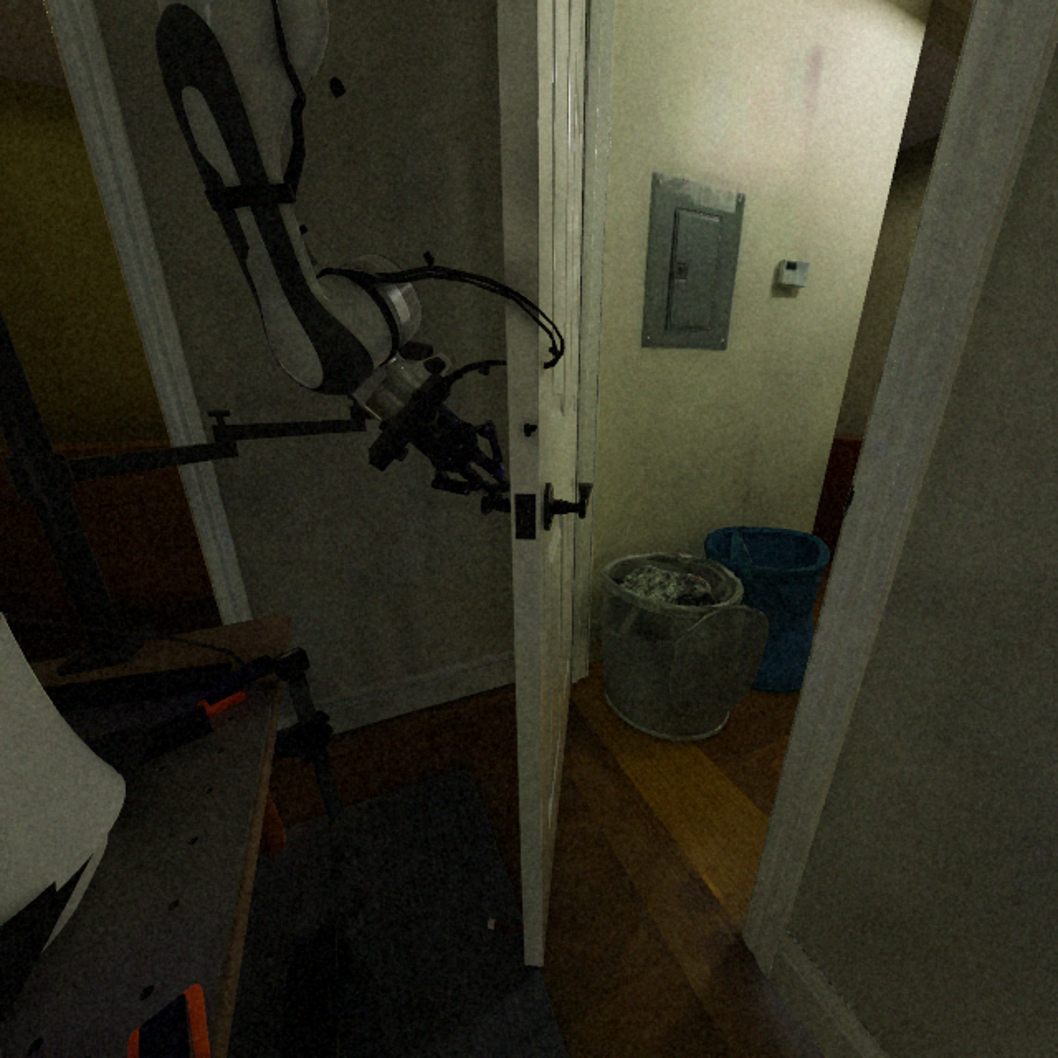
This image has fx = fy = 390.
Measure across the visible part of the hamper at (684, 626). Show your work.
Actual span ≈ 64.8 cm
Edge pixels: (684, 554), (684, 740)
Apparent span = 740 - 554 = 186 px
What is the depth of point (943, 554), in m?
0.44
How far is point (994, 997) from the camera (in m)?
0.45
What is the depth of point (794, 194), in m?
1.40
